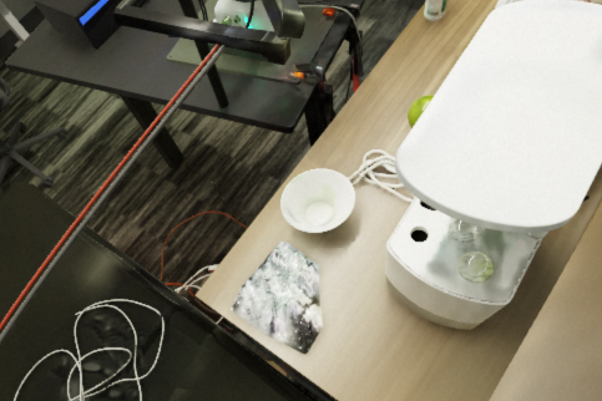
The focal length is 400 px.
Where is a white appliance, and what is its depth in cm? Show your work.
Position in the image: (546, 121)
Opposite edges: (431, 100), (582, 201)
Size in the image = √((582 − 431)² + (201 − 100)²) = 182 px
Actual size ≈ 15.1 cm
Distance from the camera = focal length × actual size ÷ size in the image = 400 × 15.1 ÷ 182 = 33.2 cm
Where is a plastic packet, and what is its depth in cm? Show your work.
Position in the image: (273, 297)
Opposite edges: (264, 334), (313, 261)
Size in the image = √((313 − 264)² + (334 − 261)²) = 88 px
Actual size ≈ 14.3 cm
Distance from the camera = focal length × actual size ÷ size in the image = 400 × 14.3 ÷ 88 = 65.0 cm
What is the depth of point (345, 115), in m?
0.778
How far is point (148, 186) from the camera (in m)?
2.235
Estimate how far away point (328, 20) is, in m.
1.120
